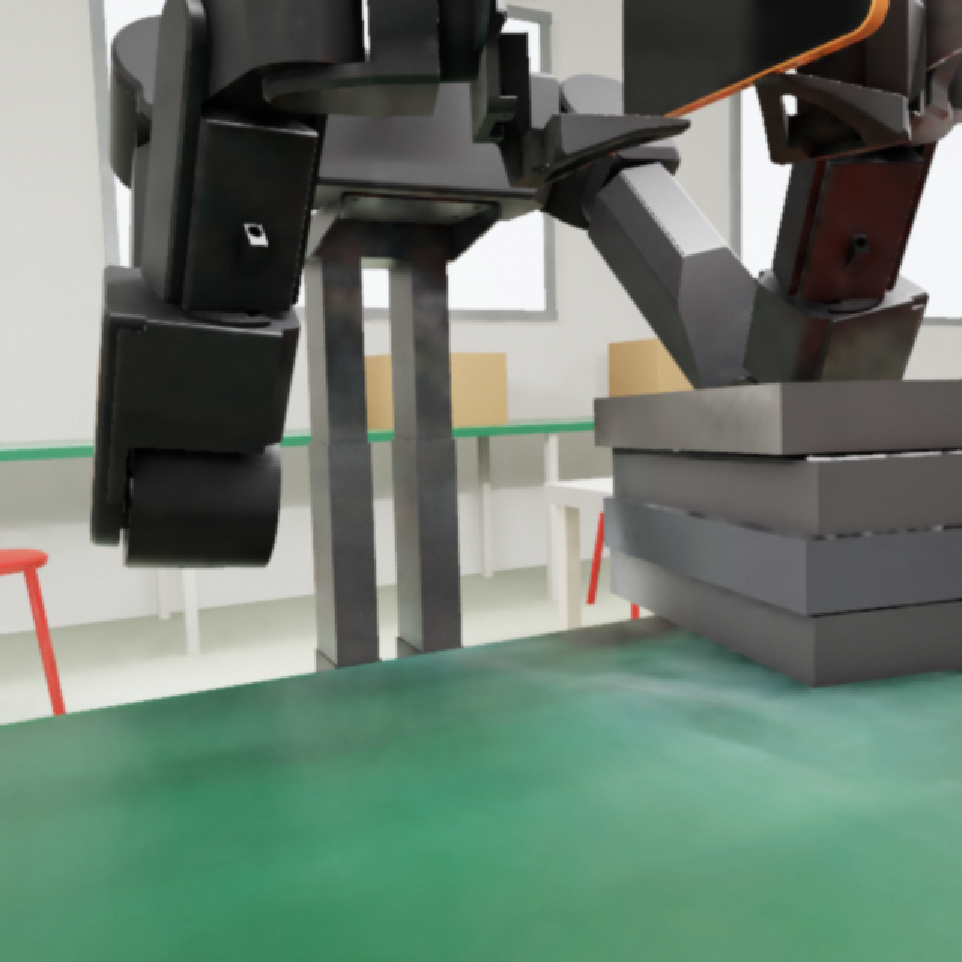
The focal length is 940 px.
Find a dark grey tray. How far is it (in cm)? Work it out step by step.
Position in the image: (800, 421)
Opposite edges: (777, 383), (779, 455)
Span in the image = √((779 − 777)² + (455 − 383)²) = 72 px
Actual span ≈ 3.2 cm
Distance = focal length × actual span / span in the image = 940 × 3.2 / 72 = 41.8 cm
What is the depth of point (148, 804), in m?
0.318
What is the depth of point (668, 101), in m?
0.478
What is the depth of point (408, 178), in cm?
81.6
